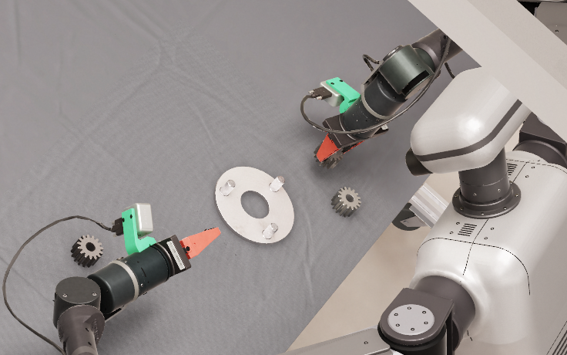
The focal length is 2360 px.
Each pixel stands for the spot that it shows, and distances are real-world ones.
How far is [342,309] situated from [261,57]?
116.2 centimetres

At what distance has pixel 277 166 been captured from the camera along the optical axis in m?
3.743

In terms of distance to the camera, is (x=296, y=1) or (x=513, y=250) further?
(x=296, y=1)

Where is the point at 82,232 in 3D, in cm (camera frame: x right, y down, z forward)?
(-29.8, 8.1, 348.3)

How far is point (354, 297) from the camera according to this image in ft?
16.198

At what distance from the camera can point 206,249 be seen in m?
3.582

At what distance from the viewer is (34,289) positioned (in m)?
3.388

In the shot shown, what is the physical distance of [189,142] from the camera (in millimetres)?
3679

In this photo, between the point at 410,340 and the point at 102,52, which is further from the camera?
the point at 102,52

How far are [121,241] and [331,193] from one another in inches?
16.39

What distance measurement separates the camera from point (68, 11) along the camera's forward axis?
3.700m

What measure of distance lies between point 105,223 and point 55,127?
0.562 ft

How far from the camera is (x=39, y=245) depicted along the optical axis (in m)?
3.433

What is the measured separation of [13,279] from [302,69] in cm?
73.1

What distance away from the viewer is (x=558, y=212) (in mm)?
3189

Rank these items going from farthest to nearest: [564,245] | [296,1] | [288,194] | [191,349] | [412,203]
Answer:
[412,203], [296,1], [288,194], [191,349], [564,245]

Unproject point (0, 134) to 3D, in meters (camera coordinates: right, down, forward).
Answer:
(-0.421, -0.064, 3.505)
